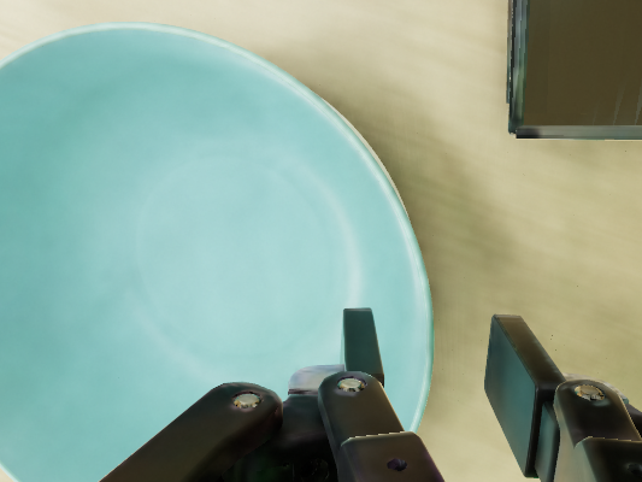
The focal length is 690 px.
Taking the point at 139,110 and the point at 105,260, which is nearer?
the point at 139,110

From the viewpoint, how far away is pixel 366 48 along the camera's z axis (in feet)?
0.778

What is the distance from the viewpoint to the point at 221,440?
108 mm

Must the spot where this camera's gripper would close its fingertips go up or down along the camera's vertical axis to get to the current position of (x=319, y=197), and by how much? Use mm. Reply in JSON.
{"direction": "up", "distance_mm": 42}

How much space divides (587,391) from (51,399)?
0.205m

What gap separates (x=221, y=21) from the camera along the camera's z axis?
0.811 feet

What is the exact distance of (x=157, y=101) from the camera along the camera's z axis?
0.246 m

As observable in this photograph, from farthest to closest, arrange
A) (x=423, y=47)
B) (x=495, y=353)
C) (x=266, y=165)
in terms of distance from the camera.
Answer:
(x=266, y=165) > (x=423, y=47) > (x=495, y=353)

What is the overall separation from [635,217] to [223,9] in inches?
6.29

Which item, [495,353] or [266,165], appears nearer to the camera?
[495,353]

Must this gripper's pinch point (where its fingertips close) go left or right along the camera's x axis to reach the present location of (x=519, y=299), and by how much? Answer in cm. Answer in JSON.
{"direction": "right", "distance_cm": 4.5}

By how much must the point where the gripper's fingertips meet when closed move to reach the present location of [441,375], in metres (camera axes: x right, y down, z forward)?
(0.019, 0.025, 0.090)

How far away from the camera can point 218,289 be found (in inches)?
10.72

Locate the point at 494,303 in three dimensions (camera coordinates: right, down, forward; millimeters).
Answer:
(63, 23, 250)

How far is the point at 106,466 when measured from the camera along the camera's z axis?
0.256 m

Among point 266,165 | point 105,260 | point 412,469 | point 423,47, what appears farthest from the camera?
point 105,260

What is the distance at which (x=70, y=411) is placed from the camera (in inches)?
10.37

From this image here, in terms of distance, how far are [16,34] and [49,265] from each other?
9.1cm

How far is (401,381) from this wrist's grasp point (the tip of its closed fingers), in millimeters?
52

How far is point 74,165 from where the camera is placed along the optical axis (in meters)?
0.259

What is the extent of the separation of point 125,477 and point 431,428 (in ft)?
0.622

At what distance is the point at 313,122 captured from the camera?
0.230 m

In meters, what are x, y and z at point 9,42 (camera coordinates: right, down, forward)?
(-0.122, -0.077, 0.271)

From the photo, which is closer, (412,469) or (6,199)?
(412,469)

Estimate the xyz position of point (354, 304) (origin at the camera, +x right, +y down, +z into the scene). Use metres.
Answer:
(0.013, 0.024, 0.257)

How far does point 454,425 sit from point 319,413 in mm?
156

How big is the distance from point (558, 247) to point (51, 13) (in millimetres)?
206
